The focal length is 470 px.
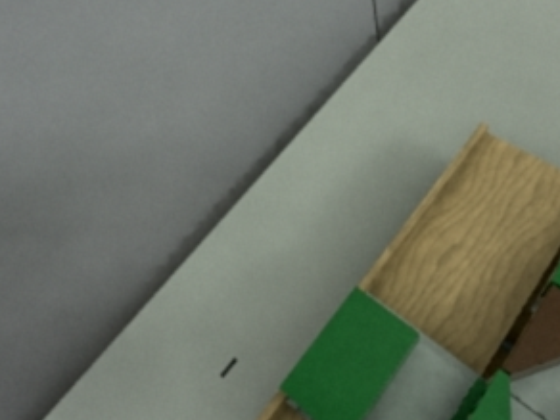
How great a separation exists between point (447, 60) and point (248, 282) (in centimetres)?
19.3

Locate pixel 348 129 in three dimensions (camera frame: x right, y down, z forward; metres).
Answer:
(0.047, -0.053, 0.296)

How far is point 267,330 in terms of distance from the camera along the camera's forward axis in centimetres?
25.7

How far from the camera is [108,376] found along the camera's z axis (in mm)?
272

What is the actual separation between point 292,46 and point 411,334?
0.194 metres

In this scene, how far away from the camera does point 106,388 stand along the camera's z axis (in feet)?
0.883

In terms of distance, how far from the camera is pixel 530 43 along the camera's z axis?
286 millimetres

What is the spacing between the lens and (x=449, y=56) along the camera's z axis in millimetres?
299

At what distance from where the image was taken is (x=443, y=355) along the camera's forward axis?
18.4cm

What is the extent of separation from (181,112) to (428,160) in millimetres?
143

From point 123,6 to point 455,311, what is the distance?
0.616 ft

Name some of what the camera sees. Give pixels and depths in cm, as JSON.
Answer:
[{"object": "maze", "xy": [468, 261], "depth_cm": 20.0}]

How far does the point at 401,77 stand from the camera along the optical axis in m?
0.302

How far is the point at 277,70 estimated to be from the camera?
0.961ft

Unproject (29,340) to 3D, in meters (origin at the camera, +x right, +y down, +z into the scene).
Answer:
(-0.125, 0.065, 0.270)
